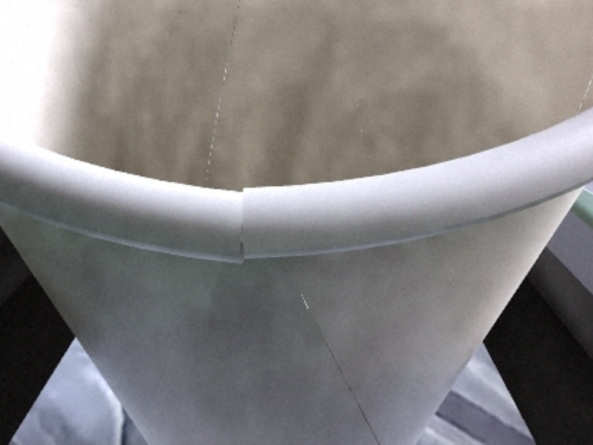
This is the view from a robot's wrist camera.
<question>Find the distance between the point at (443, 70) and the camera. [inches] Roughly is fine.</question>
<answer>4 inches.</answer>
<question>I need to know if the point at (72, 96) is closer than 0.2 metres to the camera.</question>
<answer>Yes.</answer>
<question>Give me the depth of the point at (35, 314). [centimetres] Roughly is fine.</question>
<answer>8 centimetres.</answer>
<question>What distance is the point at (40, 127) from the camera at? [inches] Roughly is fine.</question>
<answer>3 inches.</answer>
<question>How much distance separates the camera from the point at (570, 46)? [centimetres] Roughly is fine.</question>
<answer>7 centimetres.</answer>
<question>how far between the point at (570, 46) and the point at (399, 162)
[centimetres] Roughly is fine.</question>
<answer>4 centimetres.</answer>
